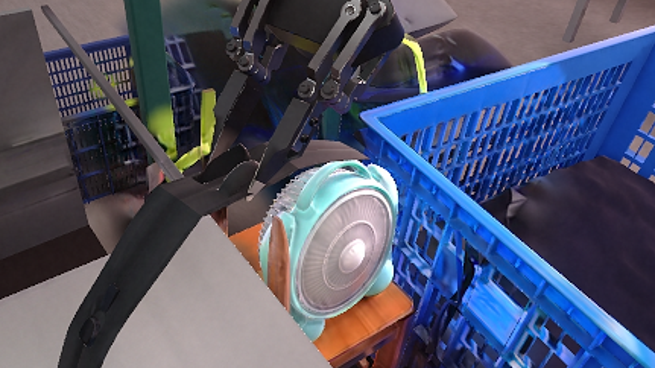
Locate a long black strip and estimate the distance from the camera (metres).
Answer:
(117, 301), 0.253 metres

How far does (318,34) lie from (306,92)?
0.107 feet

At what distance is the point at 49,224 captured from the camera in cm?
108.1

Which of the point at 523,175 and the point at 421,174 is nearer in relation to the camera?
the point at 421,174

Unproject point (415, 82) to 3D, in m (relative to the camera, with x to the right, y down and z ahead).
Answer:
(0.193, -0.224, 1.197)

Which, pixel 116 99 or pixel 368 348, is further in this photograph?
pixel 368 348

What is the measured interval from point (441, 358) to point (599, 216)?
0.611 meters

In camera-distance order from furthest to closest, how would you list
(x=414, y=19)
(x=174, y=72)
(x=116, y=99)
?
(x=414, y=19), (x=174, y=72), (x=116, y=99)

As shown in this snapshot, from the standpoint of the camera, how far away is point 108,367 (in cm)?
37.1

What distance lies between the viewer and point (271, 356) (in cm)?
39.3

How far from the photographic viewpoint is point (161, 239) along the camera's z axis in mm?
258

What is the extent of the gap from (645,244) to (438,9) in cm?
99.2

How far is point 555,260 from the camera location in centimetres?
119.8

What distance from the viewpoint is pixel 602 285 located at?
1.159 metres

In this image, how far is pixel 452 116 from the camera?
3.459 feet

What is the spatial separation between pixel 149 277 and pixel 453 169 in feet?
3.261

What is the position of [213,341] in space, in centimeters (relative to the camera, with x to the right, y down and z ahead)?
(-8.6, 11.8, 39.7)

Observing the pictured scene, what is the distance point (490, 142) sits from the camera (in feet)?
3.994
